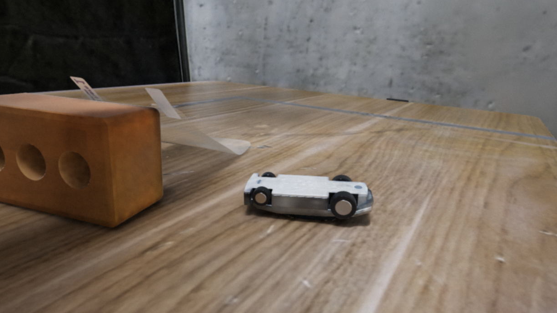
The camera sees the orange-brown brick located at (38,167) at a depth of 0.192 m.
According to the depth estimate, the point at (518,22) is 0.622 m from the camera.
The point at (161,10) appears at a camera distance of 0.844 m.
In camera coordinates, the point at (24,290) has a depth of 0.131 m.
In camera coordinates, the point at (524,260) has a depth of 0.169 m.
